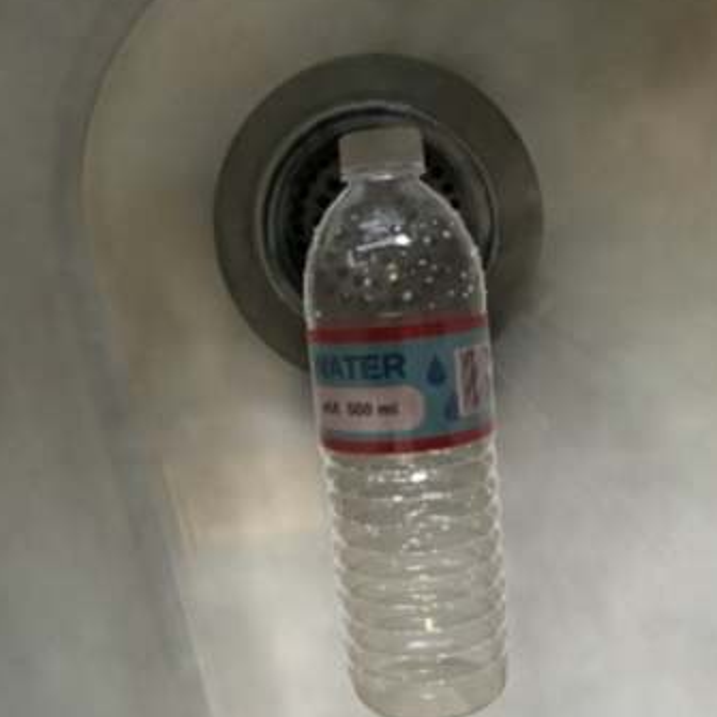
[request] Find the depth of the clear plastic bottle at pixel 435,486.
[reply] about 24.2 centimetres
[request] Guess how far the spot at 16,163 is from the lens.
[reply] about 24.9 centimetres
[request] How far from the camera would you say the spot at 153,133 is?
[reply] about 28.1 centimetres
[request] Tell me the distance from the viewpoint to the spot at 16,493.
[reply] about 22.4 centimetres
[request] From the camera, how far is the spot at 356,332?
[reply] about 23.8 centimetres
